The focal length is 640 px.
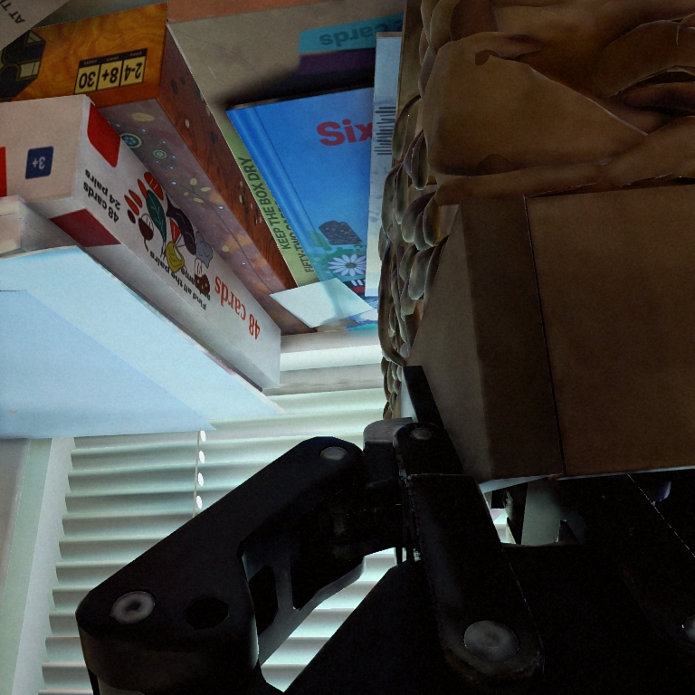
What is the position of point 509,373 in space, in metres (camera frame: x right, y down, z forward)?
(0.024, 0.004, 0.096)

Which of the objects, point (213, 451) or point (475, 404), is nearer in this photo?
point (475, 404)

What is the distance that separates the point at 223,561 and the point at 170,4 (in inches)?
8.53

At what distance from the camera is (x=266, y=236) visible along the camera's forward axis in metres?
0.400

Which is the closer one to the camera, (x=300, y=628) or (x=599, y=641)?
(x=599, y=641)

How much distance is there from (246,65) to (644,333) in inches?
8.10

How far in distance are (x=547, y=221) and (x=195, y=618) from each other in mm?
79

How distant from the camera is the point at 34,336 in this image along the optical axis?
1.095ft

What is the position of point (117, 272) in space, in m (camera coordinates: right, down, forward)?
(-0.111, -0.036, 0.307)

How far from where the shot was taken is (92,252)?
0.946 feet

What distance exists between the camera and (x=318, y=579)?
120 mm

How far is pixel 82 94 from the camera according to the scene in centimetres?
26.2

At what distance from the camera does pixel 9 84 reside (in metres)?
0.287

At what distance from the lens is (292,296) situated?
17.44 inches

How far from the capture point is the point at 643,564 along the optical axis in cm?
8.3

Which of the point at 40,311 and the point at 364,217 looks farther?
the point at 364,217

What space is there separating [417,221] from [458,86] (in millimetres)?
51
